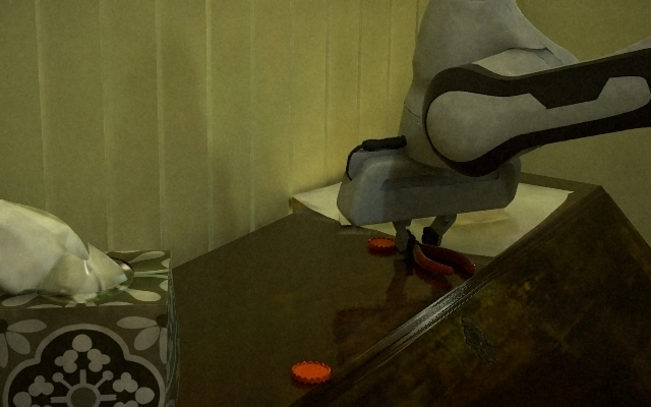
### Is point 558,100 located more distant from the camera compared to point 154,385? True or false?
true

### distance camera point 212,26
125.8cm

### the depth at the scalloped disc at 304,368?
99.2cm

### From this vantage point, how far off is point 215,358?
101.6cm

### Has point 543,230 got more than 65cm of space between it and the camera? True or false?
true

